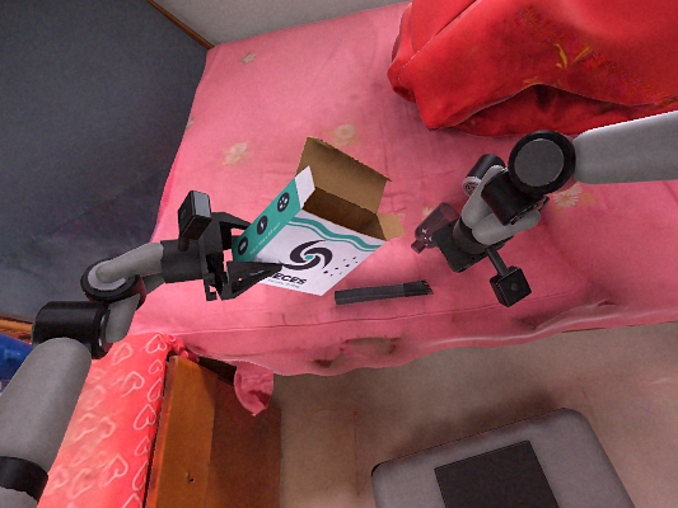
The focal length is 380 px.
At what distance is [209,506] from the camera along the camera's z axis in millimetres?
685

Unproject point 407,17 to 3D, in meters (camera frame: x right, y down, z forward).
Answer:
(0.155, -0.529, 0.841)

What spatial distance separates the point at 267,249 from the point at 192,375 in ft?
0.99

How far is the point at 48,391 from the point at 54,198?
0.51 metres

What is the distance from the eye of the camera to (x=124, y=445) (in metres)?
0.52

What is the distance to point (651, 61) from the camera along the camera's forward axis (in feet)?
2.00

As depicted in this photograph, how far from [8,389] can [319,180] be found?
37.3cm

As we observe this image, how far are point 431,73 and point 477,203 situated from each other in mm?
329

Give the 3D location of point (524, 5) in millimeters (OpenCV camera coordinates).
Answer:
(300, -401, 595)

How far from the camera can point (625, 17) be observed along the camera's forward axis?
0.61 meters

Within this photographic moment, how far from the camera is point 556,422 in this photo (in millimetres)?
748

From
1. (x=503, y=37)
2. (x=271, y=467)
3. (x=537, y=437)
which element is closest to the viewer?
(x=503, y=37)

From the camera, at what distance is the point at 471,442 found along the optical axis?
0.77 metres

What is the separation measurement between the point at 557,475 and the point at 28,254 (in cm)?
102.1

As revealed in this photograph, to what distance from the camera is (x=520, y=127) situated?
724 millimetres

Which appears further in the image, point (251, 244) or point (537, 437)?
point (537, 437)

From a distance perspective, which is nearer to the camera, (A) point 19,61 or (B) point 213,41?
(A) point 19,61

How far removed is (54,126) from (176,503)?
718 millimetres

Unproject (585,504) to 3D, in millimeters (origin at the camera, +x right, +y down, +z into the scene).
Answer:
(452, 459, 669)

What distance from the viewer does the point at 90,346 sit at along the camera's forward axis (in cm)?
41.4

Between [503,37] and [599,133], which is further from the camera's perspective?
[503,37]

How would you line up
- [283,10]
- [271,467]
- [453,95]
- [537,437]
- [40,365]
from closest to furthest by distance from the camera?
[40,365] < [453,95] < [537,437] < [271,467] < [283,10]

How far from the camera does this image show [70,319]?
0.41 m
